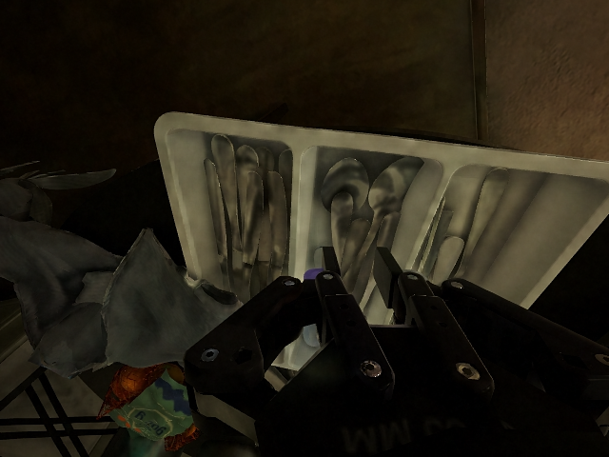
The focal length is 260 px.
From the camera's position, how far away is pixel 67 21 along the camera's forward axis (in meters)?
0.850

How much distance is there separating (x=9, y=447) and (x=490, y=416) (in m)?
1.777

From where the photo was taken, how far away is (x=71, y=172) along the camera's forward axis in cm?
118.3

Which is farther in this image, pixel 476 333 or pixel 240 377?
pixel 476 333

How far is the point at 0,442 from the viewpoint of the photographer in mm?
1032

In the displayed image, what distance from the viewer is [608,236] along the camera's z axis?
212 millimetres

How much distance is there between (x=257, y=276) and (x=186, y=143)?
0.155m

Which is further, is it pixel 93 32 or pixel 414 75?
pixel 93 32

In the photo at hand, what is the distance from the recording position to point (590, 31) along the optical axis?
665 millimetres

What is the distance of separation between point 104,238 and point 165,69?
0.823m

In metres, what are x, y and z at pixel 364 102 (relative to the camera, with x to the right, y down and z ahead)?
(0.193, -0.402, 0.840)

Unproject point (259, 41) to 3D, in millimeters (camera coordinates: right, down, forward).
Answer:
(-137, -565, 795)

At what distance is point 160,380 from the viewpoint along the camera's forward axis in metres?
0.409

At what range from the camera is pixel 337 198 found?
0.215m

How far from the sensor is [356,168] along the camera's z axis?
19.9cm

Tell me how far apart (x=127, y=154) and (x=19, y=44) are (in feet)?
1.502

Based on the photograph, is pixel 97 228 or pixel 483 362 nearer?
pixel 483 362
